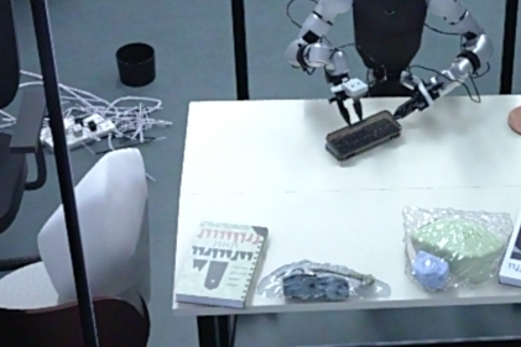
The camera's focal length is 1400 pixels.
* **the clear plastic bag at <355, 284> length estimate:** 0.9 feet
* **the clear plastic bag at <355, 284> breadth:** 0.3 feet
* **depth of the screwdriver bit case at <339, 148>:** 12.0 feet
